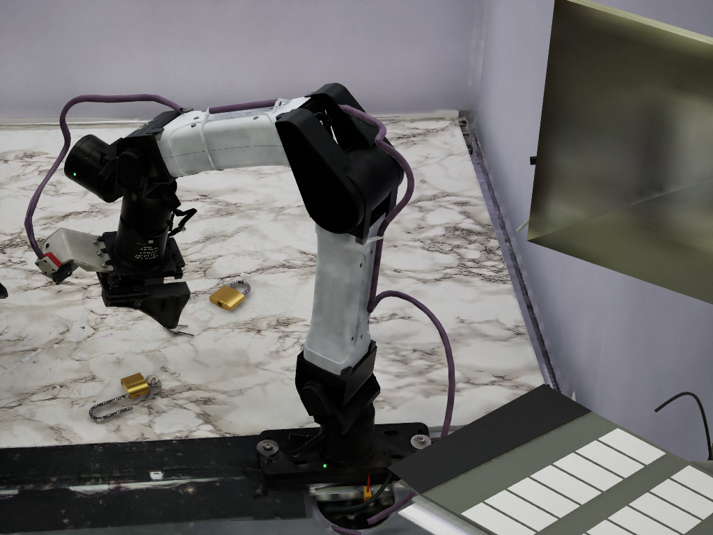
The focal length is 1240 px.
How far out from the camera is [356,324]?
4.323 ft

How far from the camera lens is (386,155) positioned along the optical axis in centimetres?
122.5

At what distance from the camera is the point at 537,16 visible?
1722mm

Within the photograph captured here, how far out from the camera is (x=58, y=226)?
1.81 meters

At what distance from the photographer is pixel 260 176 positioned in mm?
1929

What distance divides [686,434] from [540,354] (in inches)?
18.12

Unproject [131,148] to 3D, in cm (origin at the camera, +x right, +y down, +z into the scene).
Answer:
(-23.8, -12.5, 131.4)

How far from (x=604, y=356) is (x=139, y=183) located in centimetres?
58.7

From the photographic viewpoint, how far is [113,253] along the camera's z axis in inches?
56.58

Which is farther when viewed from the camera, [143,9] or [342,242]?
[143,9]

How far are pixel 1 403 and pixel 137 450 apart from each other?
190 millimetres

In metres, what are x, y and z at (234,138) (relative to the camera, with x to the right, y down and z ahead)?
(-0.123, -0.129, 1.250)

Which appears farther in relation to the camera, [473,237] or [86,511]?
[473,237]

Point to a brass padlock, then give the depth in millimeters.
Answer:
[134,383], 1537 millimeters

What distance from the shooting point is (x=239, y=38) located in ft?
6.54

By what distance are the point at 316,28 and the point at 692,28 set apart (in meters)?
0.91

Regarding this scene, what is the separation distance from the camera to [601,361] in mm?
1498

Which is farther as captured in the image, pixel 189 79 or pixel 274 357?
pixel 189 79
